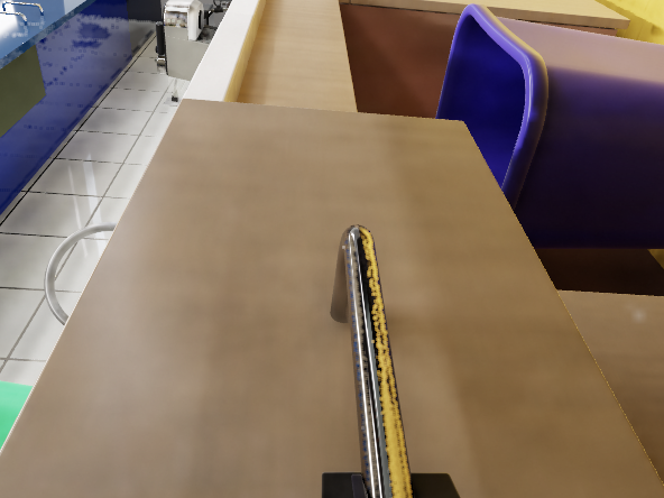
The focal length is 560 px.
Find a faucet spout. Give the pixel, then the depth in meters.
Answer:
(60, 313), 1.008 meters

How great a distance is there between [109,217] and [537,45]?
3.668 ft

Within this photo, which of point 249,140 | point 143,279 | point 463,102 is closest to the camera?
point 143,279

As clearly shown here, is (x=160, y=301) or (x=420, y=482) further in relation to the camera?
(x=160, y=301)

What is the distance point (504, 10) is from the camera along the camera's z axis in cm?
115.4

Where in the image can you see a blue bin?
(653,132)

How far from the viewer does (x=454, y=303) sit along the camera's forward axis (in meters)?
0.181

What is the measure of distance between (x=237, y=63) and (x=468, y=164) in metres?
0.413

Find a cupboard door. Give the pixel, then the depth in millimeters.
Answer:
(62,6), 1674 millimeters

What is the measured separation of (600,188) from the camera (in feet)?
2.316

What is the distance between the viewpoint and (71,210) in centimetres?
146.6

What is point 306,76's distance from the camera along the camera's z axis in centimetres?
69.1

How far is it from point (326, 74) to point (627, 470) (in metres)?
0.636

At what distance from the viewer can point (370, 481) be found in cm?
8.7

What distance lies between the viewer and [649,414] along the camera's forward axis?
30.0cm

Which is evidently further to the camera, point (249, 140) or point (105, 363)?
point (249, 140)

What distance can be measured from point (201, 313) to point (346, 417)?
54 mm

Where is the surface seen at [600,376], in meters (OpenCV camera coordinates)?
(0.076, 0.036, 0.160)

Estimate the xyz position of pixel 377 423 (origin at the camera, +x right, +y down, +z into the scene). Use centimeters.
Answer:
(0.8, 2.9, 9.4)

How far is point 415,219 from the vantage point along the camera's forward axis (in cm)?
22.1
